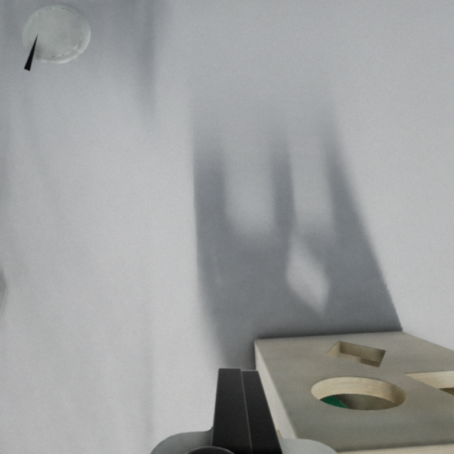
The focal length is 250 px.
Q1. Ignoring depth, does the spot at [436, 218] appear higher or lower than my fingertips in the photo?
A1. In the photo, the spot at [436, 218] appears higher than the fingertips.

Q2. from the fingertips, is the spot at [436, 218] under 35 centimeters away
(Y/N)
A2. Y

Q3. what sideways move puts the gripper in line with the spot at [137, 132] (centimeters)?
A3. Looks like 9.5 centimeters to the left.

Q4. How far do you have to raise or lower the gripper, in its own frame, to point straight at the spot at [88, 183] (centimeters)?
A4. Shift 11.8 centimeters up.

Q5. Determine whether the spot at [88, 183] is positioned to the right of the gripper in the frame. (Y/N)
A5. N

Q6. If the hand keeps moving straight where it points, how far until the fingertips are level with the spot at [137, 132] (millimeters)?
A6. Estimated 159 millimeters.

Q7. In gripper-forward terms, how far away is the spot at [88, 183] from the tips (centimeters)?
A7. 15.7 centimeters ahead.

